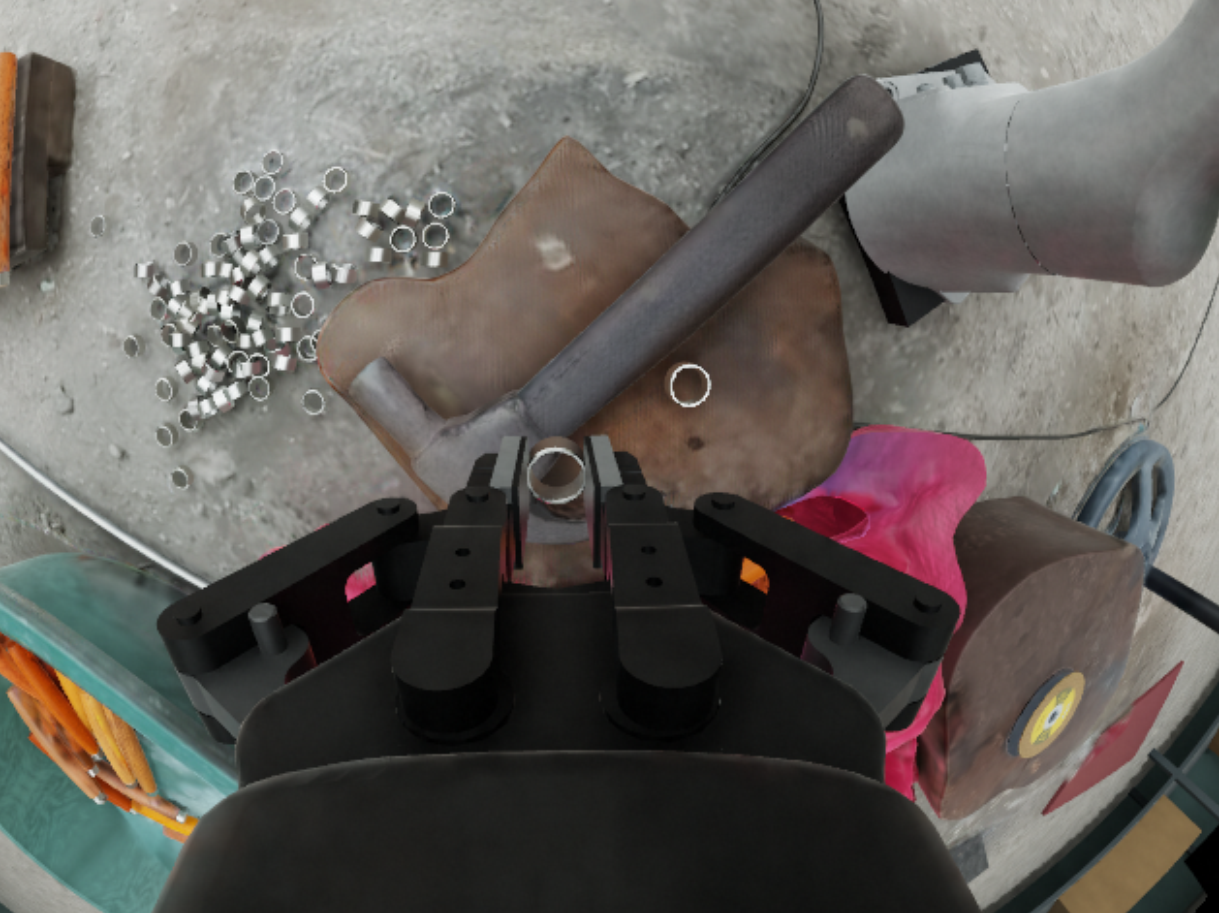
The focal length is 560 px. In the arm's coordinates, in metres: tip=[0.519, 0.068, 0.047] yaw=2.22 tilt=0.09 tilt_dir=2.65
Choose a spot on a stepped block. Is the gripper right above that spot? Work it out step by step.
Stepped block: at (28, 237)
Where the gripper would land: (545, 427)
Error right in the picture: about -0.372 m
Error up in the picture: about 0.110 m
Picture right, in the arm's axes = (cos(yaw), sin(yaw)) = (cos(2.22), sin(2.22)) = (-0.605, 0.797)
Picture up, in the arm's axes = (-sin(yaw), cos(yaw)) = (-0.797, -0.605)
Move = error right * picture right + error up * picture up = -0.372 * (-0.605, 0.797) + 0.110 * (-0.797, -0.605) = (0.137, -0.363) m
Target = tip + move = (0.519, 0.068) + (0.137, -0.363) = (0.656, -0.295) m
Length of the move = sqrt(0.137^2 + (-0.363)^2) = 0.388 m
Lined up (within 0.02 m)? 0.388 >= 0.02, so no
